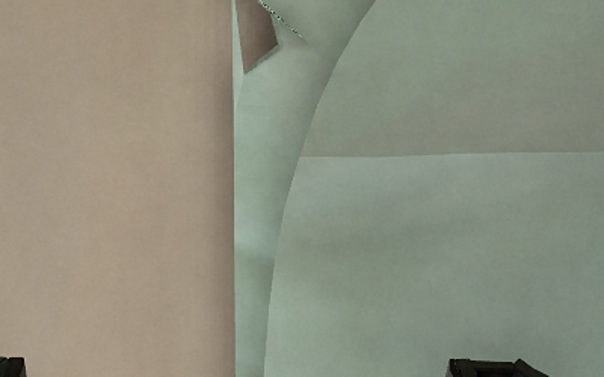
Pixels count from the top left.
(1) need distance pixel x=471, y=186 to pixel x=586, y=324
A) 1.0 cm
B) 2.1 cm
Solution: B
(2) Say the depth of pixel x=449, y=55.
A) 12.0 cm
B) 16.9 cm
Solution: A
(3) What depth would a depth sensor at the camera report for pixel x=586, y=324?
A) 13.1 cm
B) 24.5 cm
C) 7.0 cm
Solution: A
